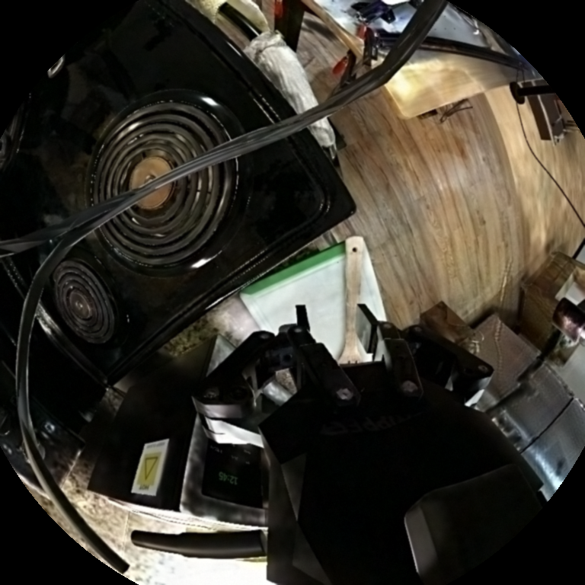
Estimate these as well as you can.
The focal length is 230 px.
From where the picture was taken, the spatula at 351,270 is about 32.2 cm away.
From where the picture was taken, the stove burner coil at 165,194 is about 20.6 cm away.
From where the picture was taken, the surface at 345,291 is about 34.6 cm away.
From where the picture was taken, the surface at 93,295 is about 24.7 cm away.
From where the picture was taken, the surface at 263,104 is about 18.1 cm away.
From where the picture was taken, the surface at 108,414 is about 37.5 cm away.
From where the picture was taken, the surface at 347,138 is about 94.4 cm away.
